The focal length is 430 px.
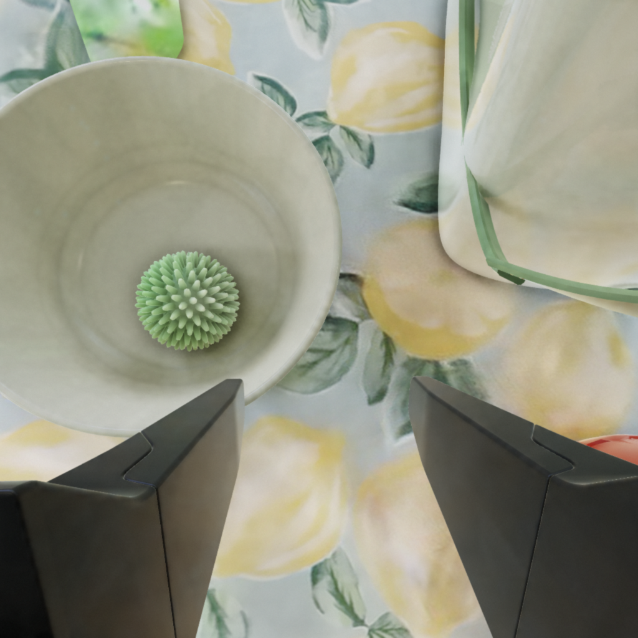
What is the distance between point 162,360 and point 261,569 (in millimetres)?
109

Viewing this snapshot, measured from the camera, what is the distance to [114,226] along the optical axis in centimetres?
21.6

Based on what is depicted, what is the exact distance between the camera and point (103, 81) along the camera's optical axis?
0.17 meters

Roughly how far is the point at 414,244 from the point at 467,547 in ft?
0.58

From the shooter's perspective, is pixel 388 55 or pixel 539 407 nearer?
pixel 539 407

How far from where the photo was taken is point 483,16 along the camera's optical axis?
17.7 centimetres

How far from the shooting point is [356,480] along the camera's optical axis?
8.33 inches

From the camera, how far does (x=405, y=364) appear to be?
0.728 ft

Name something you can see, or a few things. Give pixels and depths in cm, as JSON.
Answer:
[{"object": "spiky green ball", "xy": [169, 306], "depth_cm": 17.4}]

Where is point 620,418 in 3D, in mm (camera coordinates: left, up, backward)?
(-157, -52, -224)

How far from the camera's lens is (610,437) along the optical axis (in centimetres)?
19.4

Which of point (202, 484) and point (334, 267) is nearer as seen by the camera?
point (202, 484)

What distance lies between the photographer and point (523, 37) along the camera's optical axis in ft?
0.33

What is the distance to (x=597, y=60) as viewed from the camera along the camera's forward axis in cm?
9.0

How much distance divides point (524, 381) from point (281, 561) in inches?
5.93

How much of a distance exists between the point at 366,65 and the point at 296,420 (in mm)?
202

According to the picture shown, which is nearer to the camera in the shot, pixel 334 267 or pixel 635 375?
pixel 334 267

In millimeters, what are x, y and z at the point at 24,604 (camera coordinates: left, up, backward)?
(23, -23, -34)
